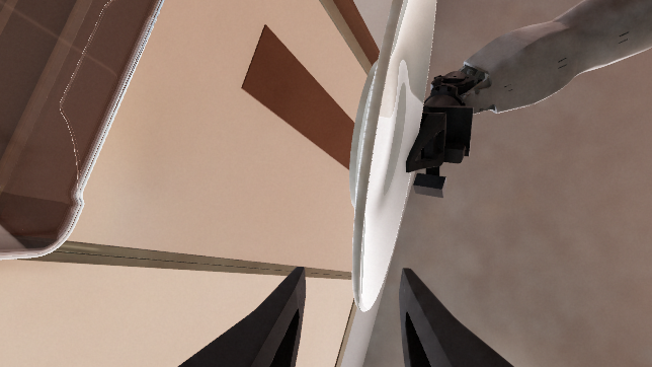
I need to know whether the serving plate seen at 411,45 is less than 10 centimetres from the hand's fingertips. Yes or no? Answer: No
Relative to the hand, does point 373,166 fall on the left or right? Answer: Right
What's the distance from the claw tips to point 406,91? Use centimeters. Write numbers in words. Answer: Twenty-two centimetres
